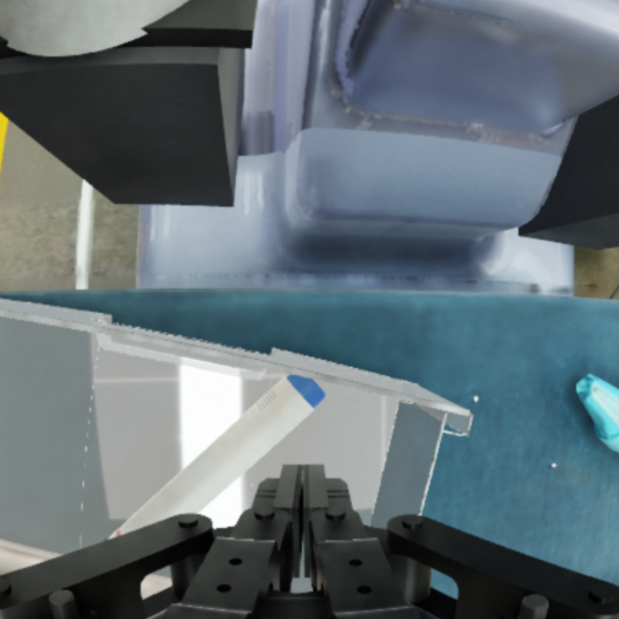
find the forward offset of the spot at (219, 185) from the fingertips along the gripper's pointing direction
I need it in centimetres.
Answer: Roughly 29.6 cm
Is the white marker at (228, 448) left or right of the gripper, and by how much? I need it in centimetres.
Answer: 3.0 cm left
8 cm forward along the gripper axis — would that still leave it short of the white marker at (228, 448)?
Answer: No
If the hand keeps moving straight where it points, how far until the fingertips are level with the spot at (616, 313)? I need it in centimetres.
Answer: Roughly 8.8 cm
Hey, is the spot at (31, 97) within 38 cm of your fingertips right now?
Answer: Yes
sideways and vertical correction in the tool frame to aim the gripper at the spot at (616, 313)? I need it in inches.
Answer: 6.8 in right and 2.3 in up
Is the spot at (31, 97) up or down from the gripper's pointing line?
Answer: Up
